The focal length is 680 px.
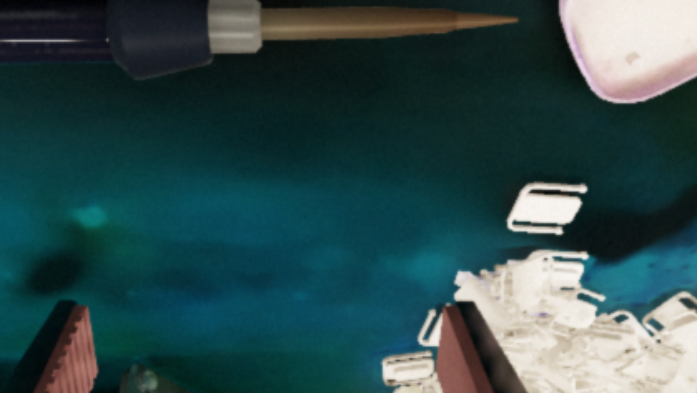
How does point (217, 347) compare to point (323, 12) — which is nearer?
point (323, 12)

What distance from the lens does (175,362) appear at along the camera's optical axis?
0.259 metres

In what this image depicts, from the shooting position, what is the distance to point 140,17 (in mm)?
141

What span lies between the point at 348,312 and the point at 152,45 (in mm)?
138

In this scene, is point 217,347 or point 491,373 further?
point 217,347

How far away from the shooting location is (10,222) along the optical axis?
0.661 feet

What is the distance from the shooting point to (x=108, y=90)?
6.93 inches

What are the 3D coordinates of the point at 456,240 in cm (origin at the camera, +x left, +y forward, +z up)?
(-3.5, 23.2, -1.5)

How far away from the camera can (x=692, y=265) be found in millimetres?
255

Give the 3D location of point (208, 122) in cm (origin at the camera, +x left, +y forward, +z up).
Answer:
(3.9, 18.7, 2.1)

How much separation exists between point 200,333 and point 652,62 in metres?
0.172

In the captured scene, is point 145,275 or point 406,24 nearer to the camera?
point 406,24

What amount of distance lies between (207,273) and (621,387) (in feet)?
0.546

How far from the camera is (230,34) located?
14.9cm

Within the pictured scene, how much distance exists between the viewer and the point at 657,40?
0.612 feet

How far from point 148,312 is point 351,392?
0.319 feet

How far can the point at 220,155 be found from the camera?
0.195m
